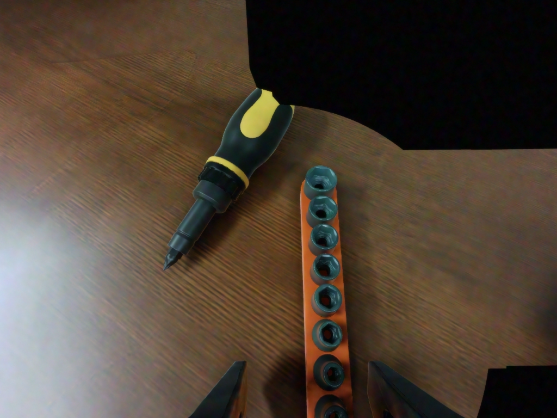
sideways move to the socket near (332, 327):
right by 1 centimetre
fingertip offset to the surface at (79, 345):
left by 10 centimetres; up by 0 centimetres; forward by 2 centimetres
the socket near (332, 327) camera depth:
10 centimetres
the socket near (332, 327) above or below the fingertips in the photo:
above
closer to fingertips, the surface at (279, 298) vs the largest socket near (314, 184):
the surface at (279, 298)
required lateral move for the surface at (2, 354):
left
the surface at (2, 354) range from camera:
11 centimetres
